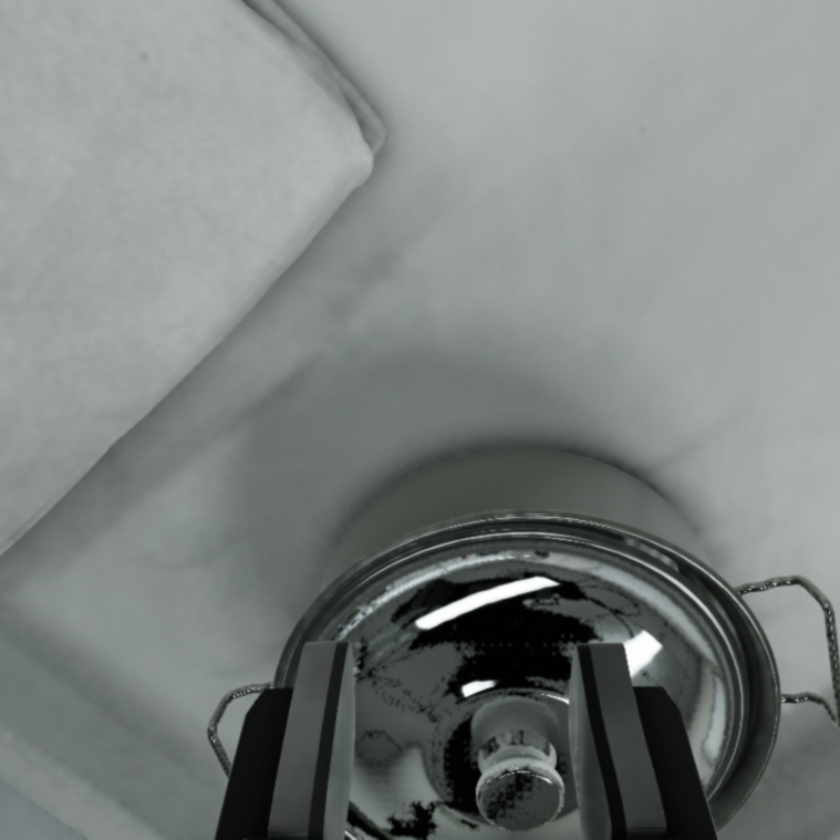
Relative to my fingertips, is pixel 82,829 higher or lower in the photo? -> lower
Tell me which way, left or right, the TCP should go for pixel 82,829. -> left
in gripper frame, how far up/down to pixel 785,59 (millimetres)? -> up 79 mm
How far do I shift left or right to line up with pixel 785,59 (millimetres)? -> right 57 mm
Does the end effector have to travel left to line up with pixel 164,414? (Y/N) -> Y
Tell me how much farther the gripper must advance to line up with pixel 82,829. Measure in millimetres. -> roughly 48 mm
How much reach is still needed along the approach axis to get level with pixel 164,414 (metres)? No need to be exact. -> roughly 0.07 m
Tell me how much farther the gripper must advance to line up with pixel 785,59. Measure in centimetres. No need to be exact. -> roughly 7 cm
